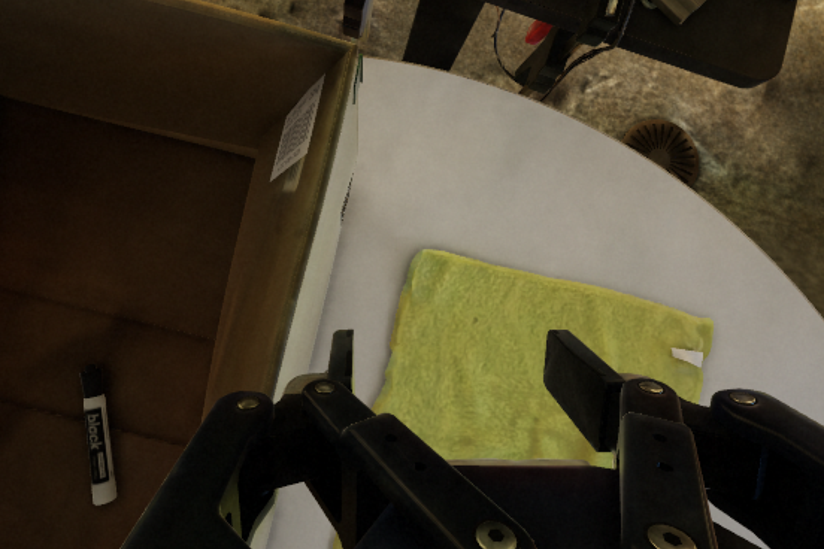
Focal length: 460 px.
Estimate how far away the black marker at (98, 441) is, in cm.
38.8
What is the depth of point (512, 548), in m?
0.064
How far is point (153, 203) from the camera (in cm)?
44.2
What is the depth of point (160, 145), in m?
0.448
